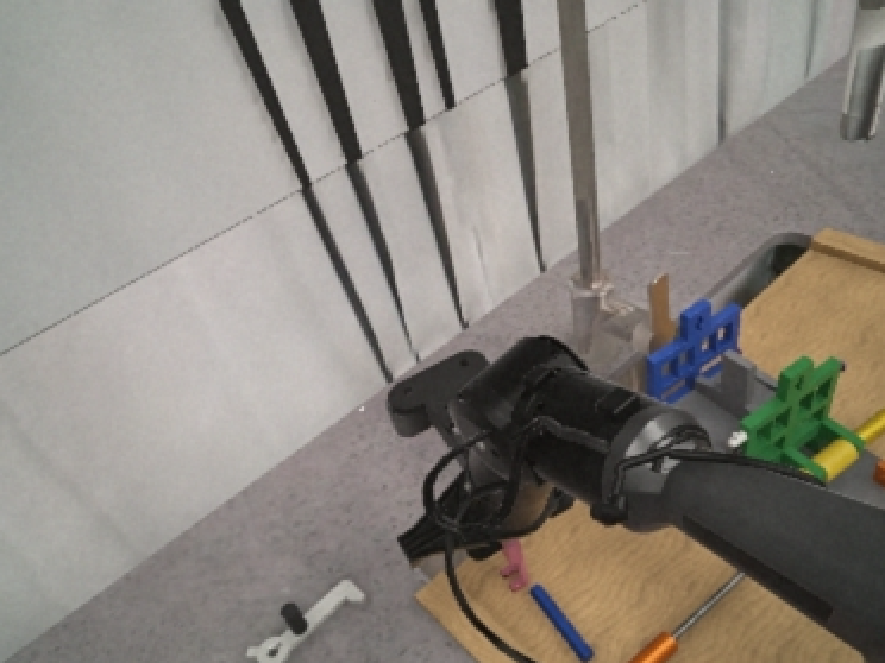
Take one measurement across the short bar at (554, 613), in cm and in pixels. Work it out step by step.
True size ~ 7.3 cm
Endpoints: (532, 585), (589, 659)
Apparent size = sqrt((589 - 532)**2 + (659 - 585)**2) = 93 px
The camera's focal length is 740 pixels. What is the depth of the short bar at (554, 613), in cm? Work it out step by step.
Depth = focal length * true size / apparent size = 740 * 7.3 / 93 = 58.1 cm
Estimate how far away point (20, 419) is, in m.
0.581
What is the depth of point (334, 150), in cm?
67.1
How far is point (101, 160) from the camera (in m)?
0.546
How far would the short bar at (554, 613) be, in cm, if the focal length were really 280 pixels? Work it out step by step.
Depth = focal length * true size / apparent size = 280 * 7.3 / 93 = 22.0 cm
